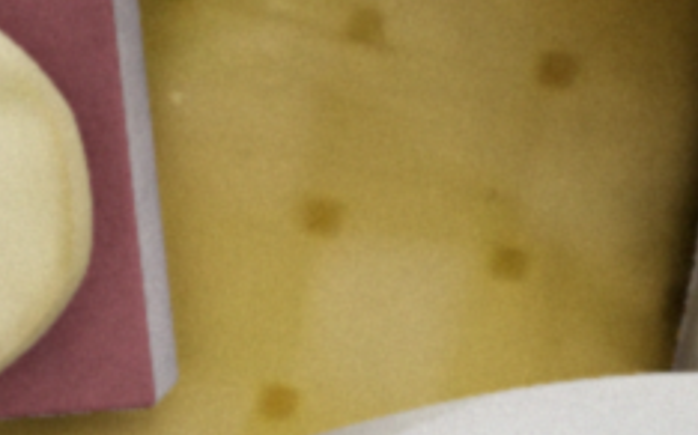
Is the spot at pixel (445, 418) nearer the camera than the spot at pixel (49, 251) is? Write 1 for yes and 0 for no.

1

The spot at pixel (565, 424) closer than the spot at pixel (171, 347)? Write 1 for yes and 0 for no.

1

how far apart the spot at pixel (565, 424) and the spot at pixel (159, 382)

approx 11.3 cm

The spot at pixel (159, 382) — depth?

I'd estimate 19.5 cm.

